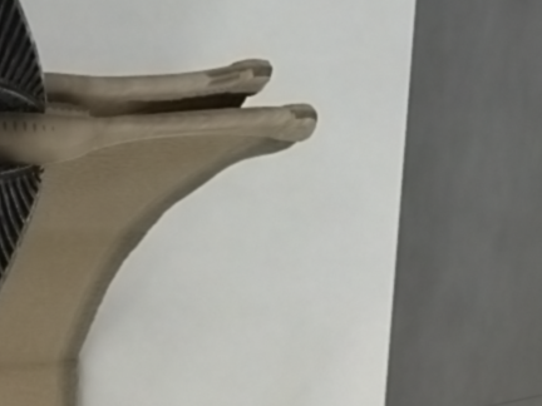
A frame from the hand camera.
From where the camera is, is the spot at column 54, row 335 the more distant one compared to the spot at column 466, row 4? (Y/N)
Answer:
N
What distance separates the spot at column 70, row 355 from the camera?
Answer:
It's about 579 mm away.
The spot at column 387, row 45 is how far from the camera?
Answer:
Approximately 594 mm.
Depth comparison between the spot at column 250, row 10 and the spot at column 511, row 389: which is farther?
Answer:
That's the spot at column 511, row 389.
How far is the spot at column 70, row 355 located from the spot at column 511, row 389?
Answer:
Somewhere around 1448 mm.
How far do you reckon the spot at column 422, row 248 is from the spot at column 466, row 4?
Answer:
Just about 449 mm.
